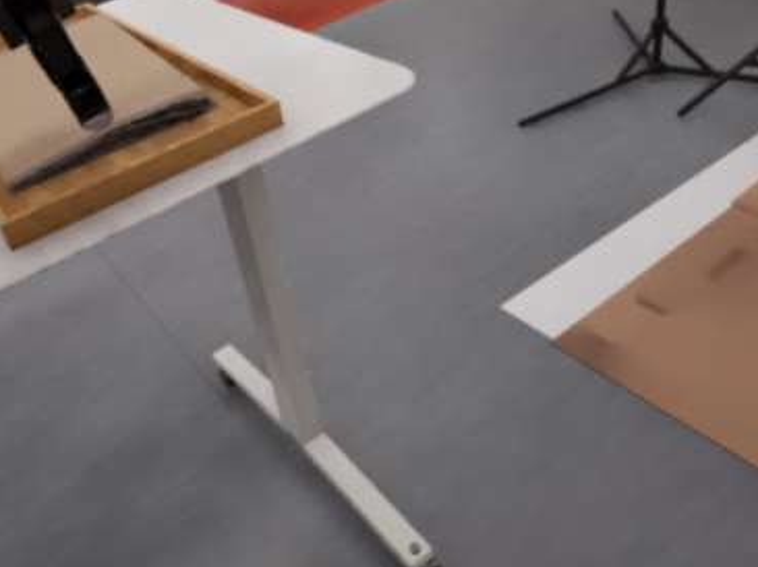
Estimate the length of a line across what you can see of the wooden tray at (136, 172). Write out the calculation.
Real size ≈ 25.2 cm
Edge pixels: (2, 233), (273, 110)
Size in the image = sqrt((273 - 2)^2 + (233 - 110)^2) = 298 px
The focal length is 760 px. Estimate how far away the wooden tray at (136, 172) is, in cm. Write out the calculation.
Depth = focal length * real size / size in the image = 760 * 25.2 / 298 = 64.3 cm
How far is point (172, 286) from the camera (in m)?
1.860
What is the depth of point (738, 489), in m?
1.158
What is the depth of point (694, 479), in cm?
118.5
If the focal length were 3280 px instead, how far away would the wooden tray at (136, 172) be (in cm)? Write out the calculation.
Depth = focal length * real size / size in the image = 3280 * 25.2 / 298 = 277.4 cm
